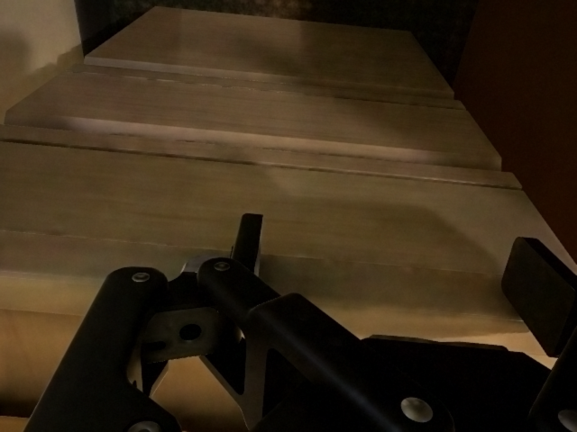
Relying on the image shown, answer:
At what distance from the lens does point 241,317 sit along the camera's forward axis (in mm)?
95

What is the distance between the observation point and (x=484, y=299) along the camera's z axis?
156mm

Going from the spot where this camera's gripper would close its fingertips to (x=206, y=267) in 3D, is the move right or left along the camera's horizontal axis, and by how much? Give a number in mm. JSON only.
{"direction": "left", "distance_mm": 54}

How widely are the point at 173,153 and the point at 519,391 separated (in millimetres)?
271

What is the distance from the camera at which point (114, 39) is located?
0.519 metres

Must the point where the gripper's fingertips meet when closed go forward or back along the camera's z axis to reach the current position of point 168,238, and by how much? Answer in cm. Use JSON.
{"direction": "forward", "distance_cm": 7.0}

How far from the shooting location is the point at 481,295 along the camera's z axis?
0.157 metres

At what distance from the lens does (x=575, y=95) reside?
415 mm

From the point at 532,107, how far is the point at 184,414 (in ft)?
1.538

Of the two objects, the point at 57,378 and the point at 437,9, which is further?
the point at 437,9

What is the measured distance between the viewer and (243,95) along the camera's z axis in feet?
1.346

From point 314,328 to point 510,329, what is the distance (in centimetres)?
9.9

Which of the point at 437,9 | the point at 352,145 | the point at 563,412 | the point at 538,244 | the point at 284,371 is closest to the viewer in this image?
the point at 563,412

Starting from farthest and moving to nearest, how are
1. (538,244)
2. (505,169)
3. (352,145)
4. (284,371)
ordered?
(505,169) → (352,145) → (538,244) → (284,371)

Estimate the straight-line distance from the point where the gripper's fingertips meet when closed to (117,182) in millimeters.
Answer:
180

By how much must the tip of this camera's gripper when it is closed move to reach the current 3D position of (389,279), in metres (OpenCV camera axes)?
(0.002, 0.016, -0.009)

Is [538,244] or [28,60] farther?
[28,60]

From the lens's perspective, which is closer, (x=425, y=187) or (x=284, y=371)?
(x=284, y=371)

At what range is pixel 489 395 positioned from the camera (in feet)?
0.268

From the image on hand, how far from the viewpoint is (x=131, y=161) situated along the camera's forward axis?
11.84 inches

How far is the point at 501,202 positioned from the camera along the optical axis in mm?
298

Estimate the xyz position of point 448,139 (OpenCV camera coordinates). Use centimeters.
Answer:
(13.1, -6.3, 37.1)

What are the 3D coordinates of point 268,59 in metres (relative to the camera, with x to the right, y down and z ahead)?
(-0.023, -0.174, 0.504)

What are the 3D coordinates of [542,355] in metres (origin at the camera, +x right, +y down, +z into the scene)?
(0.093, 0.051, 0.166)

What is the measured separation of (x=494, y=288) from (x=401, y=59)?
44.8 centimetres

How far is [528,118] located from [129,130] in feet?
1.353

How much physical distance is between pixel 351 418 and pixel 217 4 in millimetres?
791
